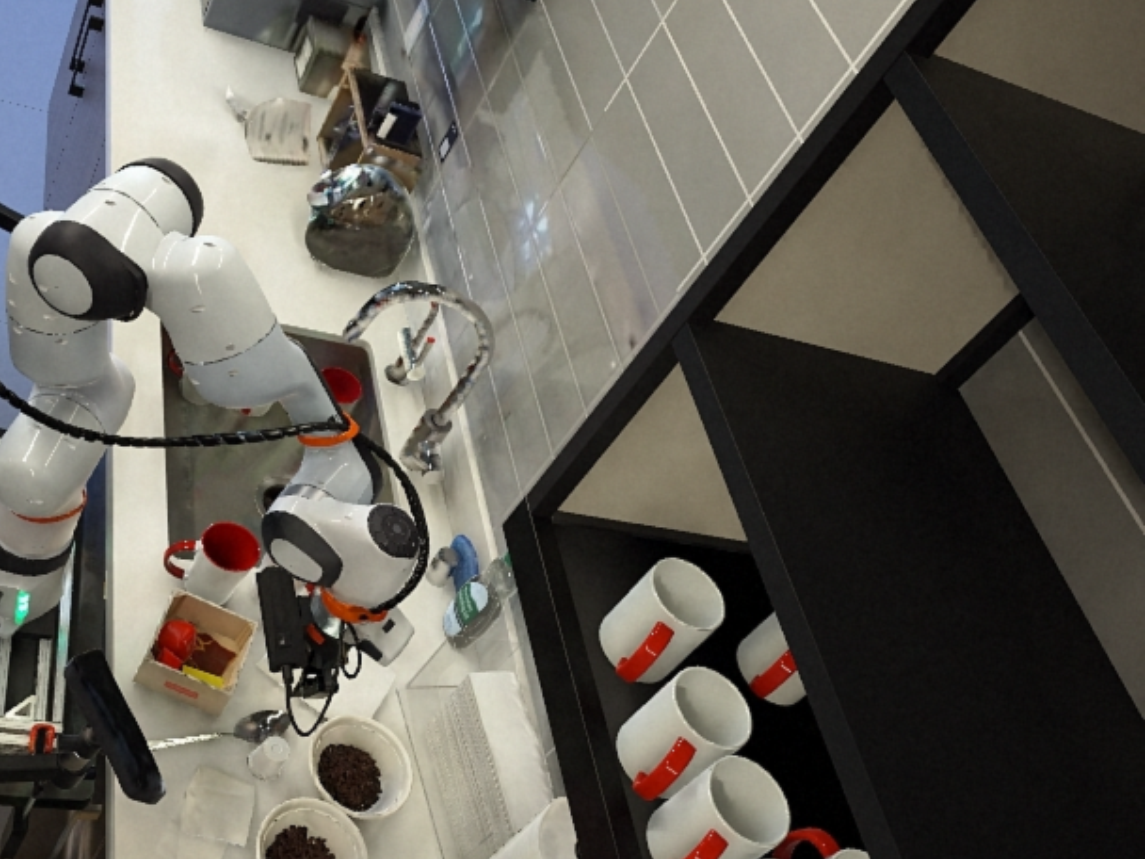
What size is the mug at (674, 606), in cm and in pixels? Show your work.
Physical size ≈ 12.7 cm
Opposite edges: (615, 666), (707, 574)
Size in the image = √((707 − 615)² + (666 − 574)²) = 130 px
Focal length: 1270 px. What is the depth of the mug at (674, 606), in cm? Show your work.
Distance from the camera = focal length × physical size ÷ size in the image = 1270 × 12.7 ÷ 130 = 124.1 cm
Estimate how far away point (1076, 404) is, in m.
1.15
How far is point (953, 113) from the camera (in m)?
0.90
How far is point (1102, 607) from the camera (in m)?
1.09
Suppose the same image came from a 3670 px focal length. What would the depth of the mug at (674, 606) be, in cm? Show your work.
Distance from the camera = focal length × physical size ÷ size in the image = 3670 × 12.7 ÷ 130 = 358.5 cm
